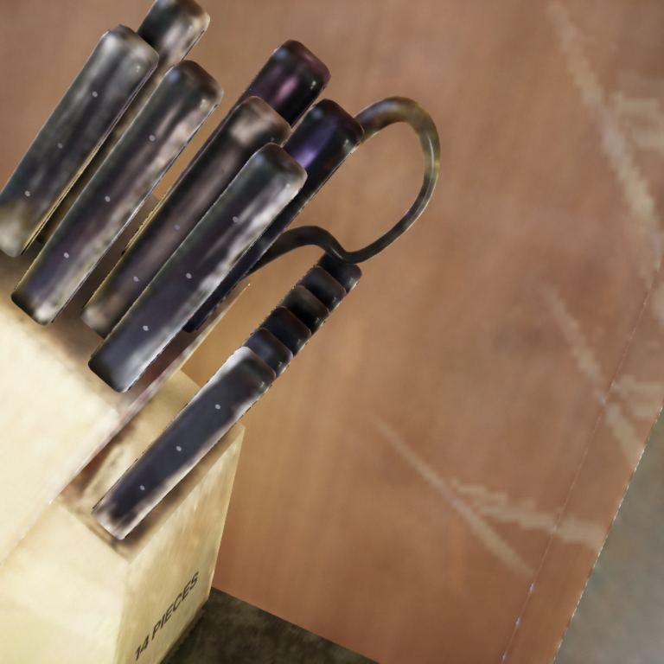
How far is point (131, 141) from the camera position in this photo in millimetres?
473

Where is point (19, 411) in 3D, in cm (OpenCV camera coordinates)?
(-11.4, 2.9, 54.5)

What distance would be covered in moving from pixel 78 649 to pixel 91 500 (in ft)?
0.232

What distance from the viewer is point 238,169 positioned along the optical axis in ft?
1.583

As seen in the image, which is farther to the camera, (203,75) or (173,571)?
(173,571)

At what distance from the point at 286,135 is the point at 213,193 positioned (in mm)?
33

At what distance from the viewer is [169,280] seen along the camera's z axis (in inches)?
19.48

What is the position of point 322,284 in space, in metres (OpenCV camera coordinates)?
(-0.004, -0.018, 0.556)

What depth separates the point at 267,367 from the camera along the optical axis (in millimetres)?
508

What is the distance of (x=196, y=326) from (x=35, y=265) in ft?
0.249

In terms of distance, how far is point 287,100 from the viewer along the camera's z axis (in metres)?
0.510

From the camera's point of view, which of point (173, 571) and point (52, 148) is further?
point (173, 571)

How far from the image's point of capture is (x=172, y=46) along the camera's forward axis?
48.9 cm

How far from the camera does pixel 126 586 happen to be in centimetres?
57.5

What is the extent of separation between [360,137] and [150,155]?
7.5 centimetres

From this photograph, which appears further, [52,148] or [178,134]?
[52,148]

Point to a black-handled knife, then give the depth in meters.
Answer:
[156,124], 0.466 meters

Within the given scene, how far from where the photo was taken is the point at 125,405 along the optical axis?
0.530 meters
